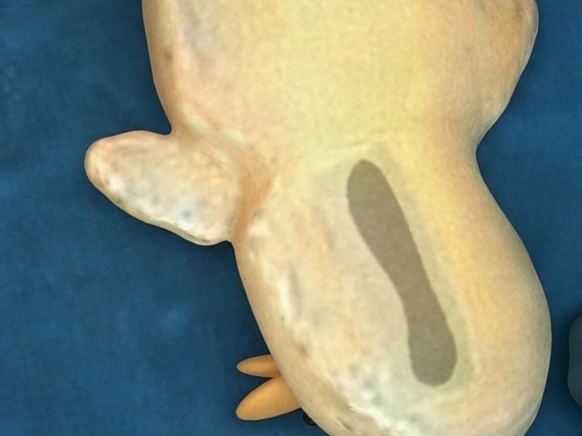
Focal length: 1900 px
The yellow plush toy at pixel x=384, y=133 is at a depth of 550 mm.
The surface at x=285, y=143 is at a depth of 550 mm.
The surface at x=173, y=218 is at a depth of 568 mm.
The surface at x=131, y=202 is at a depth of 572 mm.
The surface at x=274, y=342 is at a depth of 558 mm.
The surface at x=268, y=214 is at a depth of 549 mm.
